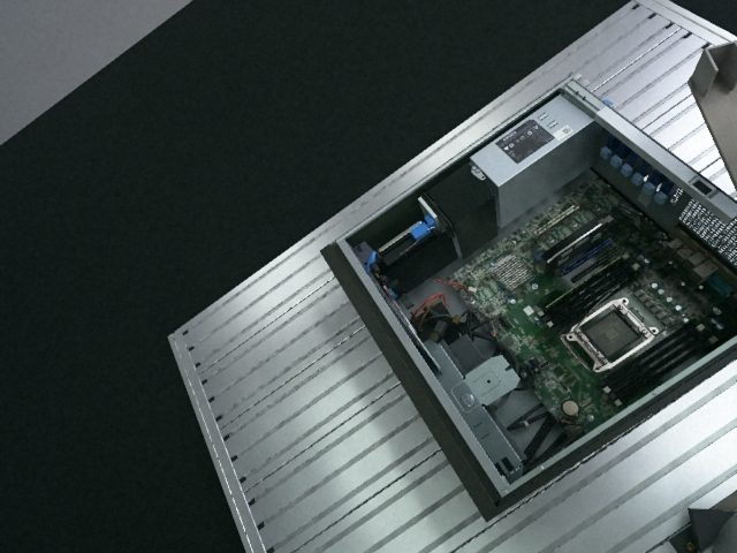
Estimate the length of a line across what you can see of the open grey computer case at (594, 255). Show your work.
True span ≈ 45.2 cm
Endpoints: (400, 383), (709, 180)
Span in the image = √((709 − 400)² + (383 − 180)²) = 370 px
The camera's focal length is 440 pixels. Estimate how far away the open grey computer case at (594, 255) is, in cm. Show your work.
Depth = focal length × true span ÷ span in the image = 440 × 45.2 ÷ 370 = 53.8 cm
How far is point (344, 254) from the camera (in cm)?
65.4
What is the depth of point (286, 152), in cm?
207.9
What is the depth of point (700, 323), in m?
0.617
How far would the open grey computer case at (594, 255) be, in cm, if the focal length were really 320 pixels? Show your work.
Depth = focal length × true span ÷ span in the image = 320 × 45.2 ÷ 370 = 39.1 cm
